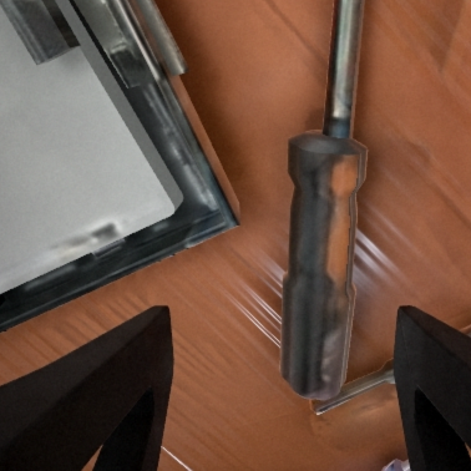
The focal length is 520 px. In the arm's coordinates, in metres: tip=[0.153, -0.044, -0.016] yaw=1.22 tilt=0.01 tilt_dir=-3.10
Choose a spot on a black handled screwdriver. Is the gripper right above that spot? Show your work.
Black handled screwdriver: at (307, 293)
Spot straight below the gripper: (283, 213)
Offset right in the image ≈ 0.006 m
Offset up in the image ≈ -0.014 m
Image right, in the arm's axes = (cos(yaw), sin(yaw)) = (cos(1.22), sin(1.22)) = (0.344, 0.939)
Image up, in the arm's axes = (-sin(yaw), cos(yaw)) = (-0.939, 0.344)
Move = offset right × image right + offset up × image up = 0.006 × (0.344, 0.939) + (-0.014) × (-0.939, 0.344) = (0.015, 0.001) m
New position = tip + move = (0.153, -0.044) + (0.015, 0.001) = (0.168, -0.043) m
Distance to move = √(0.015² + 0.001²) = 0.015 m
Lined up (within 0.02 m)? 0.015 < 0.02, so yes
